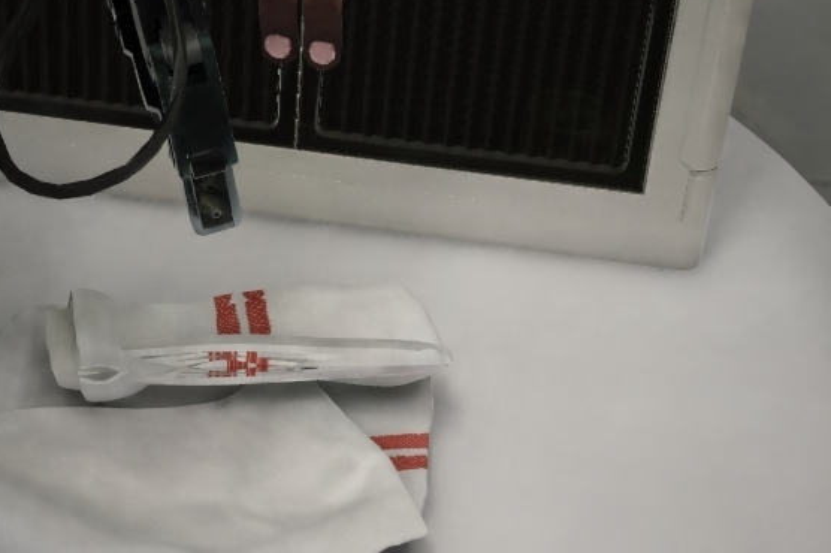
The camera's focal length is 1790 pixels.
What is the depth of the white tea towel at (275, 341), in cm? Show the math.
True size ≈ 18.5 cm
Edges: (46, 345), (439, 339)
Apparent size = √((439 − 46)² + (345 − 339)²) = 393 px
Distance = focal length × true size / apparent size = 1790 × 18.5 / 393 = 84.3 cm
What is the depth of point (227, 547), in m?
0.766
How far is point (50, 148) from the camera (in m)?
1.030
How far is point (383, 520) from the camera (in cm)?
79.0
